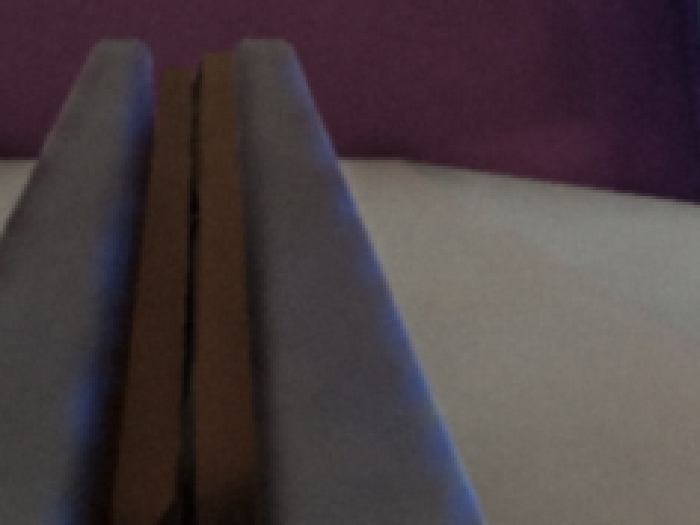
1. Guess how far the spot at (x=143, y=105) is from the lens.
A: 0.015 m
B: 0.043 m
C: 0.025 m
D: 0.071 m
D
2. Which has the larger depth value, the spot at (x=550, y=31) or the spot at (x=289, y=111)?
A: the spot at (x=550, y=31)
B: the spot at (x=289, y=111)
A
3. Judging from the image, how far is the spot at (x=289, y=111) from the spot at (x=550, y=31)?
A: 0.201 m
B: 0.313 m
B
